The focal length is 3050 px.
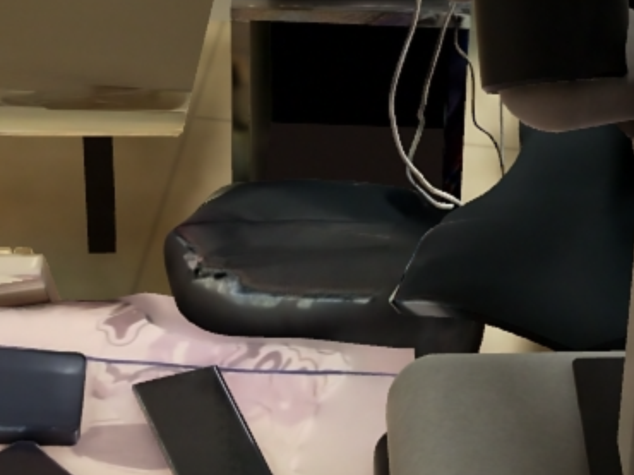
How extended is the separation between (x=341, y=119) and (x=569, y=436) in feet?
2.59

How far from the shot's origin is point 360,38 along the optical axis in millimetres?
2881

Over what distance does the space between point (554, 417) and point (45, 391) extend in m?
0.47

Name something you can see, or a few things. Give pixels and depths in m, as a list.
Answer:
- tall black smartphone [170, 405]: 2.496 m

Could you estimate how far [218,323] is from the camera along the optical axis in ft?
8.37

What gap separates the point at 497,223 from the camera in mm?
2467

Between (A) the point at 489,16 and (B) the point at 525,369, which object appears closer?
(A) the point at 489,16

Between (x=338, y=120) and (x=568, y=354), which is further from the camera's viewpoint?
(x=338, y=120)

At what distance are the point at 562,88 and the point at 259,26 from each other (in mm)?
846

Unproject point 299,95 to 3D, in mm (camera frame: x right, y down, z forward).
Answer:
(-17, -136, 2924)

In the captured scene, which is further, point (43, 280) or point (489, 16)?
point (43, 280)

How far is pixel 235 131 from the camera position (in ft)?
8.50

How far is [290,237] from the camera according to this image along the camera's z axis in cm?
254.4

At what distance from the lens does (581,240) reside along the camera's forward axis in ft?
8.04

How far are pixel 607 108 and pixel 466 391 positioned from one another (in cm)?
42.1

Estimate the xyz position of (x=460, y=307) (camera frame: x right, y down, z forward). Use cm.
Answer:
(11.3, 5.5, 240.3)

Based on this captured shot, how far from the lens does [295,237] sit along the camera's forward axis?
2544 millimetres

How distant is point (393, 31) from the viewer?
287.4 centimetres
